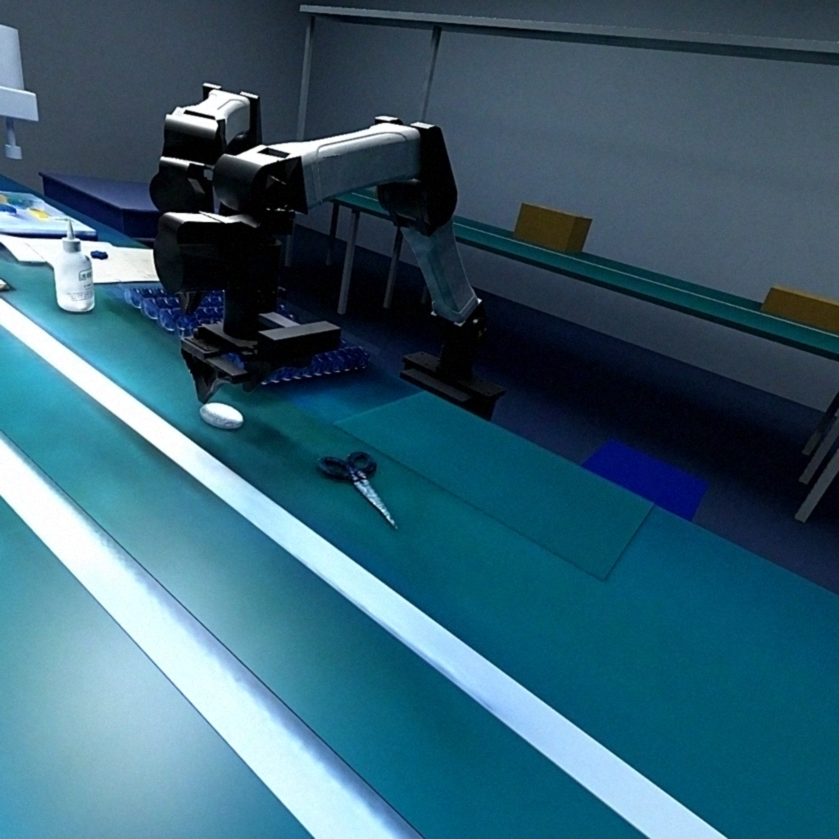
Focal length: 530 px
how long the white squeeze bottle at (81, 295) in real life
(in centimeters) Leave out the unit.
9.7
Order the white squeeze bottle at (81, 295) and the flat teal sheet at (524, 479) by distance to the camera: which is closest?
flat teal sheet
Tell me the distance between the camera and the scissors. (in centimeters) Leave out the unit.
64.3
